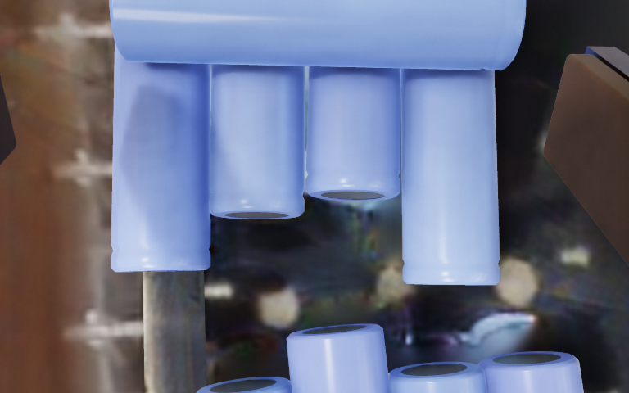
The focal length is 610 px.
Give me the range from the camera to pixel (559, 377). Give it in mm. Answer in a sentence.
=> The distance between the lens and pixel (559, 377) is 108 mm.
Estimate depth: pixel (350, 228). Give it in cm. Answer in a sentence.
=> From the lens, pixel (350, 228) is about 12.8 cm away.
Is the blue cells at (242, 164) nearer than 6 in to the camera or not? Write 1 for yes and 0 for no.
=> 1
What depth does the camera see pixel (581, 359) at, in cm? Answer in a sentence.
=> Pixel (581, 359) is at a depth of 12.7 cm.
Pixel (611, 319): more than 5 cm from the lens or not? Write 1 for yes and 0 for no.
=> 1
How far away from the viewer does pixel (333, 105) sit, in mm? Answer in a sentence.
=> Pixel (333, 105) lies at roughly 114 mm from the camera.
